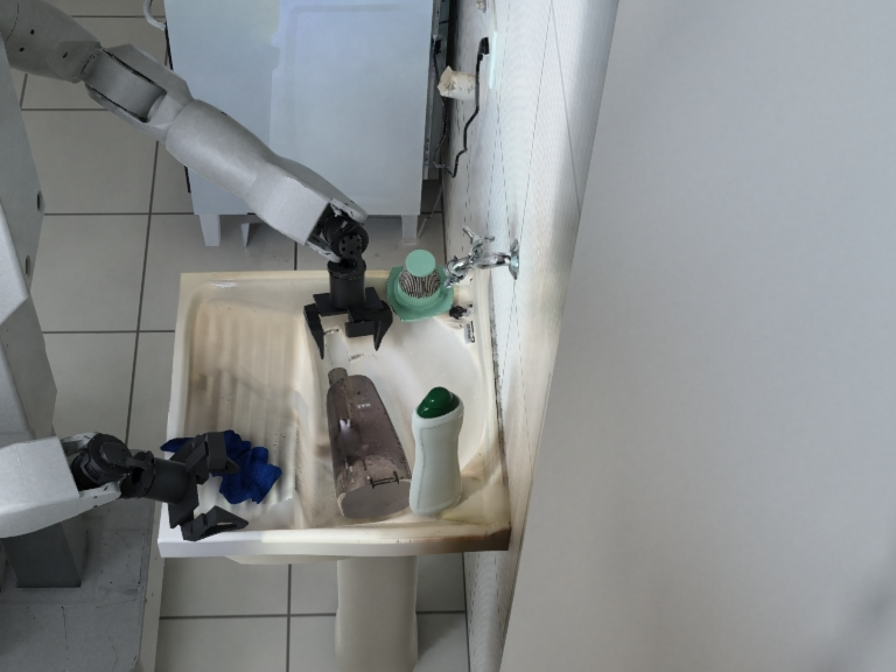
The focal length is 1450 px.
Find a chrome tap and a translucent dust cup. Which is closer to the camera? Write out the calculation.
Chrome tap: at (457, 270), depth ≈ 203.4 cm
Translucent dust cup: at (373, 474), depth ≈ 231.6 cm
Depths: 203.4 < 231.6
Closer to the camera: chrome tap
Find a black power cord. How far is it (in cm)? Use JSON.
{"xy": [483, 48], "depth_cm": 234.1}
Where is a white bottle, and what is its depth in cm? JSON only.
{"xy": [427, 497], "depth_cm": 213.9}
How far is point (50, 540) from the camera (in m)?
2.628
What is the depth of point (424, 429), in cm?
200.8
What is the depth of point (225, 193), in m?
3.437
